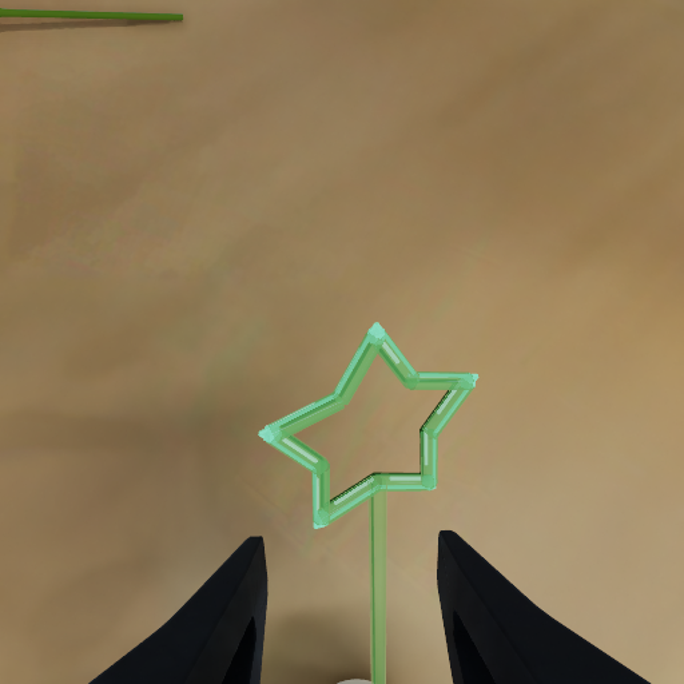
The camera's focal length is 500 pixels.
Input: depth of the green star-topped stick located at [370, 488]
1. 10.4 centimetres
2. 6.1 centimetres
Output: 1. 10.4 centimetres
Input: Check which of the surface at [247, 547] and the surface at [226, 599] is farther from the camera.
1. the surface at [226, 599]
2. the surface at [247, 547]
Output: 2. the surface at [247, 547]
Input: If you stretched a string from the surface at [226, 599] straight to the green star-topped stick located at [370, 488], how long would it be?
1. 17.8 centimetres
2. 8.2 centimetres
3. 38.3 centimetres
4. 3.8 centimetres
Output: 4. 3.8 centimetres
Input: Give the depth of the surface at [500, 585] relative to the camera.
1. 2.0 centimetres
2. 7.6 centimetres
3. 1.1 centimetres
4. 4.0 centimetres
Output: 2. 7.6 centimetres
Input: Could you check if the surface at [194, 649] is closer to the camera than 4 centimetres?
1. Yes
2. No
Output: 2. No
